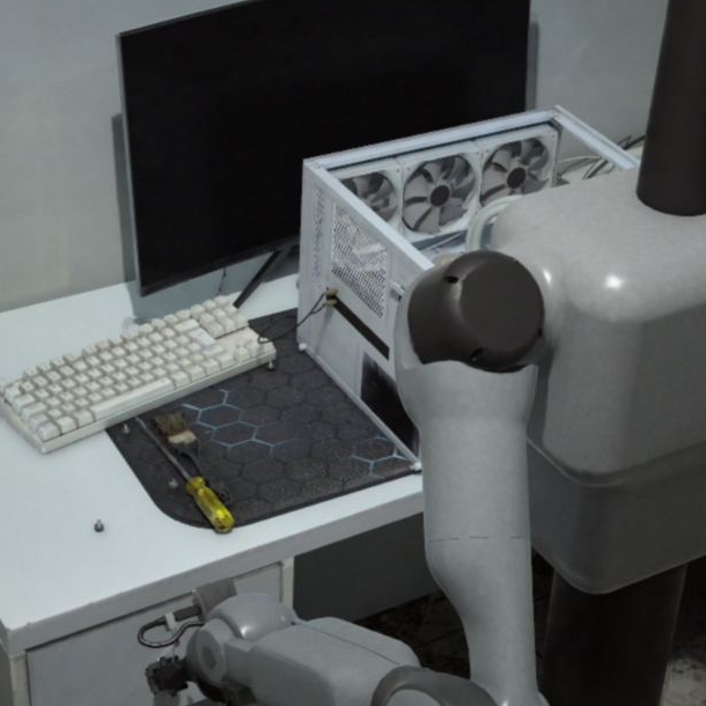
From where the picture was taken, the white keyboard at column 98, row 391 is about 7.1 ft away.
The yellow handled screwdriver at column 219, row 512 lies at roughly 6.5 ft from the camera.
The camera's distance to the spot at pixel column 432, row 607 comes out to 10.3 ft.
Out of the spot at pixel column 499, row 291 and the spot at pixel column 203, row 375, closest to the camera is the spot at pixel column 499, row 291.
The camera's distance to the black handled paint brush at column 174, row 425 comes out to 7.1 ft.
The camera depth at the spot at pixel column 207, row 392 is 7.3 ft.
